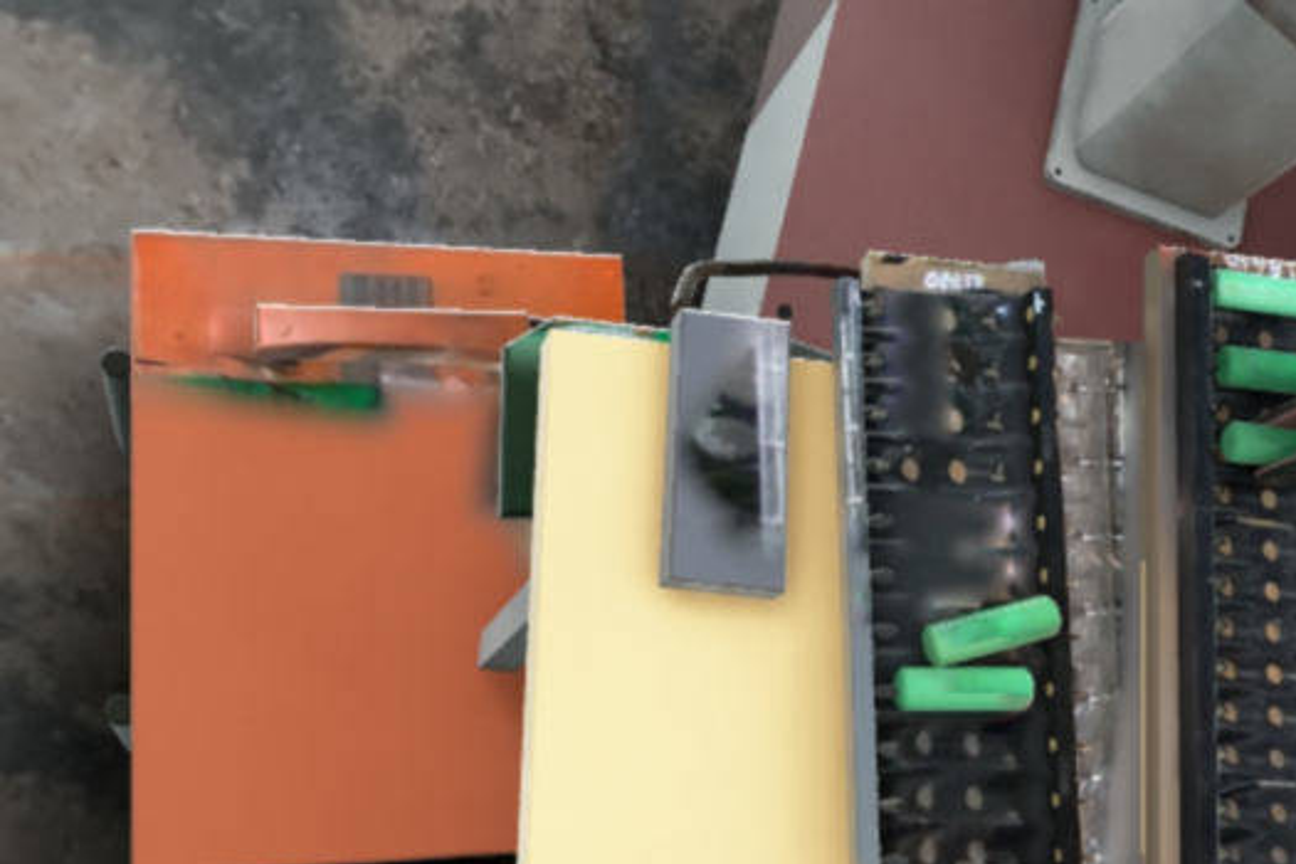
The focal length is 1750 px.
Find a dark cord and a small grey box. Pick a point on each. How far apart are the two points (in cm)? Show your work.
Dark cord: pixel (847, 272), depth ≈ 92.4 cm
Small grey box: pixel (707, 378), depth ≈ 81.0 cm
Difference across the image ≈ 9.8 cm
Depth difference = 92.4 − 81.0 = 11.4 cm
Straight-line distance = √(difference across the image² + depth difference²) = √(9.8² + 11.4²) = 15.0 cm
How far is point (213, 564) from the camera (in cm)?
121.2
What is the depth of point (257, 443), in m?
1.24
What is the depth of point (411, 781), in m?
1.24
